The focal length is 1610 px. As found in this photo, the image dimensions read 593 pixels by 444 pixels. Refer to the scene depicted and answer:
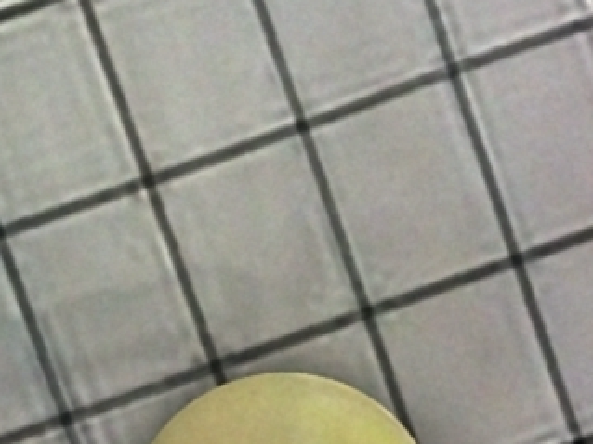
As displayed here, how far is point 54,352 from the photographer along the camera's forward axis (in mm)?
380

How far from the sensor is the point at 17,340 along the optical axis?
1.244ft

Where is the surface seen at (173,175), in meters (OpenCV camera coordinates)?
(-0.029, -0.011, 0.377)

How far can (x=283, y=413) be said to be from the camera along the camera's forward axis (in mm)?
357

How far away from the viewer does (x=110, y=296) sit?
380mm

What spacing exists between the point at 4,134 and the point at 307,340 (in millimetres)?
87

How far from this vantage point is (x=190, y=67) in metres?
0.37

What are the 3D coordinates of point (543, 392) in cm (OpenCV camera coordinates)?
(5.9, 4.1, 39.3)

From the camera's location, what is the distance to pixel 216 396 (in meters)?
0.38

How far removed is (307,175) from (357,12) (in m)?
0.04

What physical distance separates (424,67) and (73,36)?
0.08 m

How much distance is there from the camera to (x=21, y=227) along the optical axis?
0.38m

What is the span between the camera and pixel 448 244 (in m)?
0.39

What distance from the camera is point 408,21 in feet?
1.24

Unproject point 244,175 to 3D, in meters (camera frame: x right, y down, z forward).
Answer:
(-0.012, -0.011, 0.378)
